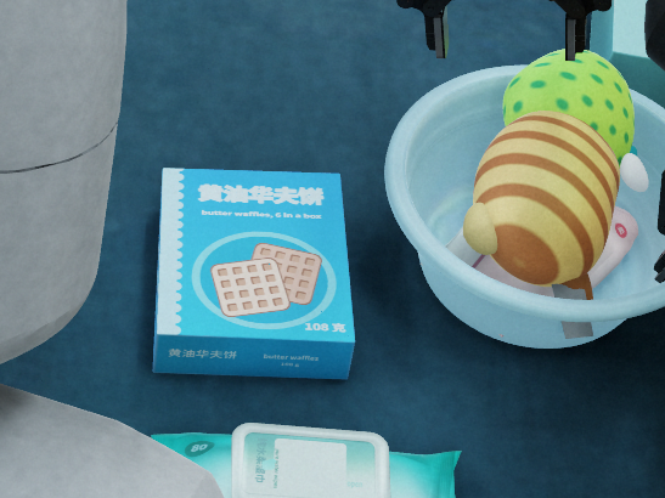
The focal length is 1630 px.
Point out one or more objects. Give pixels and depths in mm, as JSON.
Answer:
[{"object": "plush toy", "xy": [535, 187], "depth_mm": 1127}, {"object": "blue waffle box", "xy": [248, 296], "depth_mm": 1154}]

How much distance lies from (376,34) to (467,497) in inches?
18.82

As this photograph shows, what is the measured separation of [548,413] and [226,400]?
0.763ft

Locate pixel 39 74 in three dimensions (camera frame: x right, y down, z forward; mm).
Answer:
(-93, -55, 519)

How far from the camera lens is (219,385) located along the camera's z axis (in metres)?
1.16

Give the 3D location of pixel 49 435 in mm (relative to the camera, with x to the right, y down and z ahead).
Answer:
(-111, 73, 639)

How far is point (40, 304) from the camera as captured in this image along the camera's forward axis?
22.54 inches

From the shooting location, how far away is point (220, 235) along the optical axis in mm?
1190

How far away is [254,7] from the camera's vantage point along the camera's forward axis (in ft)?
4.70

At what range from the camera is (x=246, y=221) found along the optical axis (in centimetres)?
120.2

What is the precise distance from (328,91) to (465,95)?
15.7cm

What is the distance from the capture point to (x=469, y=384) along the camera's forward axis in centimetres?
118.3

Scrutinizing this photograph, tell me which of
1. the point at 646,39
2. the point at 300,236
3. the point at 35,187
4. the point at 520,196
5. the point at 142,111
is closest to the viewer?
the point at 35,187

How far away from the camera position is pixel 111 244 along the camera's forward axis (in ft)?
4.04

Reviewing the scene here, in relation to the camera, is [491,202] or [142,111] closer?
[491,202]

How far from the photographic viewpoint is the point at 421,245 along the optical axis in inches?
44.86

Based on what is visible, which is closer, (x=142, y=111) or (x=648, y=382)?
(x=648, y=382)

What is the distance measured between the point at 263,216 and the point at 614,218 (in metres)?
0.28
